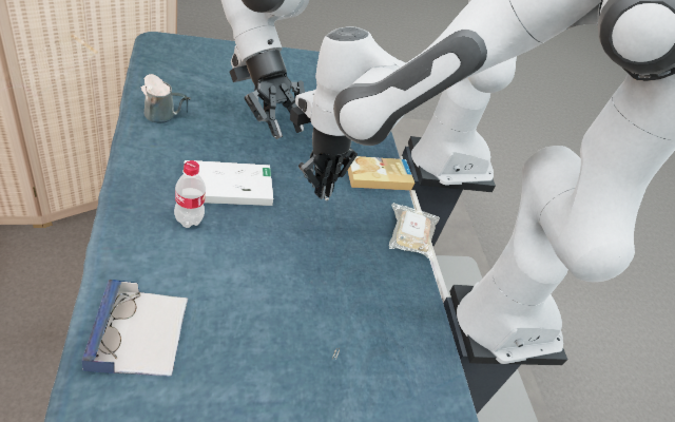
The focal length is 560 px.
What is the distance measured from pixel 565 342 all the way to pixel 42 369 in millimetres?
1810

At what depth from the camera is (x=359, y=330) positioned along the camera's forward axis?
107.4 cm

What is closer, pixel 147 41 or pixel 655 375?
pixel 147 41

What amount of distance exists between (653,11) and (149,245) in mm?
923

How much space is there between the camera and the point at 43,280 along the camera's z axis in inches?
72.30

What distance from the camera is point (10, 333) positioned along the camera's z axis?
1.686 m

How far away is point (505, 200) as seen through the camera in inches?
104.36

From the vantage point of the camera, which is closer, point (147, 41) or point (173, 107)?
point (173, 107)

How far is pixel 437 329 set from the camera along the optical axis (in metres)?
1.116

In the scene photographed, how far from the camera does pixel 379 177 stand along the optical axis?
136.1 cm

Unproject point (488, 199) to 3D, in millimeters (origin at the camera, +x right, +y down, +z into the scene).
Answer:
(716, -52, 2629)

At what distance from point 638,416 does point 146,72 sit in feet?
6.504

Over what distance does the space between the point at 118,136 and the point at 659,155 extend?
1.104m

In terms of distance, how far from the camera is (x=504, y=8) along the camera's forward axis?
73.2cm

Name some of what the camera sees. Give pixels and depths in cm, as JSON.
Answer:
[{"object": "plastic wrapped bread", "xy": [421, 226], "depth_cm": 126.8}, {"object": "dark framed eyeglasses", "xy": [113, 344], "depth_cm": 94.3}, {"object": "clear bottle", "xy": [190, 206], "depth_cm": 110.4}, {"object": "grey metal pitcher", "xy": [162, 110], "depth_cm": 135.0}]

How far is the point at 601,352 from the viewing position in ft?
6.989

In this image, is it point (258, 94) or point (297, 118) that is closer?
point (297, 118)

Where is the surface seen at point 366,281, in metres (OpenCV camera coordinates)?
(0.061, 0.147, 1.164)
